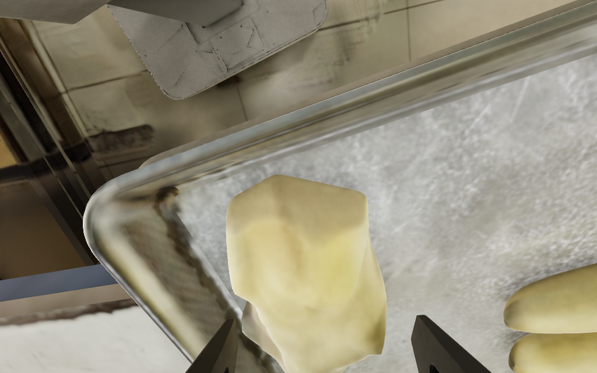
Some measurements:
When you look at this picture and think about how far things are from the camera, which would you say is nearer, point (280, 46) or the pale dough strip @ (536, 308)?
The pale dough strip @ (536, 308).
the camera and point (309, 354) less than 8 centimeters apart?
No.
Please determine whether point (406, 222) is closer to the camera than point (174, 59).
Yes.
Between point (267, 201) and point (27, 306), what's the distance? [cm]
23.4 centimeters.
